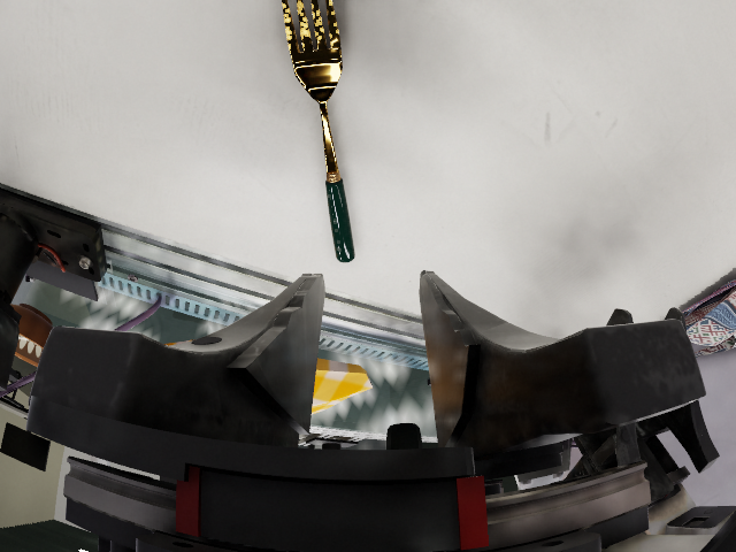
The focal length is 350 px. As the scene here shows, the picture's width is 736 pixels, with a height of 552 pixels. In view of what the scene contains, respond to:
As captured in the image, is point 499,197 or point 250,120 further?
point 499,197

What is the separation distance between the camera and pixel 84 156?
173 mm

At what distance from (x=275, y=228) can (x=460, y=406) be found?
189mm

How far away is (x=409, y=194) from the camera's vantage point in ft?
0.715

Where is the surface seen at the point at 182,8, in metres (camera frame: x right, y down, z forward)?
(-0.088, -0.127, 0.116)

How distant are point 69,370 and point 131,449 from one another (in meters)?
0.017

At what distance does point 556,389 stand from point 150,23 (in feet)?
0.684

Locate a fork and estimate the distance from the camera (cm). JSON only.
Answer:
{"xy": [326, 62], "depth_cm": 14.6}

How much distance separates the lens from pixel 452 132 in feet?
0.594

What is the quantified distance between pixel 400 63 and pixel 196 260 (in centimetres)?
22.0

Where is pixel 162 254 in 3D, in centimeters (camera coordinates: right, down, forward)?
(-17.4, -1.8, 26.3)

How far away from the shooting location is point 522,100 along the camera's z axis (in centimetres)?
16.2

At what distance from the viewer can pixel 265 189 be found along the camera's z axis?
21.1 cm

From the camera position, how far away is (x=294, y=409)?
10.1 cm

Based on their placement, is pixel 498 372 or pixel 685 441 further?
pixel 685 441

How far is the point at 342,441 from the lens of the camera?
888mm

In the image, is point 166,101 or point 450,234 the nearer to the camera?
point 166,101

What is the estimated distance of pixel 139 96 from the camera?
5.87 inches
